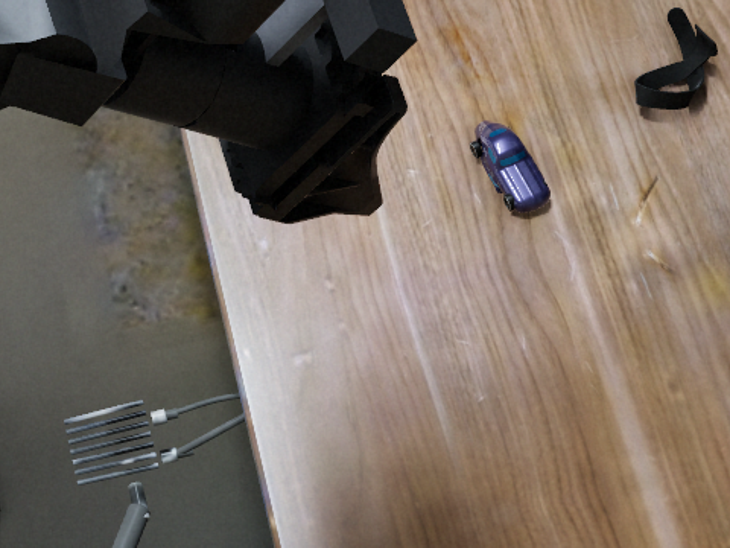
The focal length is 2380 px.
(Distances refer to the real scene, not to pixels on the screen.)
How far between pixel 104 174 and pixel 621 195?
115.1cm

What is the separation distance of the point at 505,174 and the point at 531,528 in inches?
9.42

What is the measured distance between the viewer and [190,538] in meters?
2.329

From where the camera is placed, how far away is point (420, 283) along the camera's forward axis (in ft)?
4.809

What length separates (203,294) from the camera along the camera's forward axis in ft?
8.118

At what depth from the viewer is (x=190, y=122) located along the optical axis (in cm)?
114.0

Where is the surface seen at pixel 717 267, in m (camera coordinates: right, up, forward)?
(0.216, 0.004, 1.465)

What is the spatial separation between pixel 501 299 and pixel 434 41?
7.94 inches

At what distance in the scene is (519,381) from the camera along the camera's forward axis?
1427 millimetres

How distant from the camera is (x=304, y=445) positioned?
1.409 m

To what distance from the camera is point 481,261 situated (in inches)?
57.99

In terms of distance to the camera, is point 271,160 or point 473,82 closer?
point 271,160

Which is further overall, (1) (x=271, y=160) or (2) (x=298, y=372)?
(2) (x=298, y=372)

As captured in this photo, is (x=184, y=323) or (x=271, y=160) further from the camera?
(x=184, y=323)

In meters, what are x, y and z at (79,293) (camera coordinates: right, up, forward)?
(-0.297, -0.020, 2.479)

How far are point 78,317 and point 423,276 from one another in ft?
3.446

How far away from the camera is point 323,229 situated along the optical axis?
1489 mm
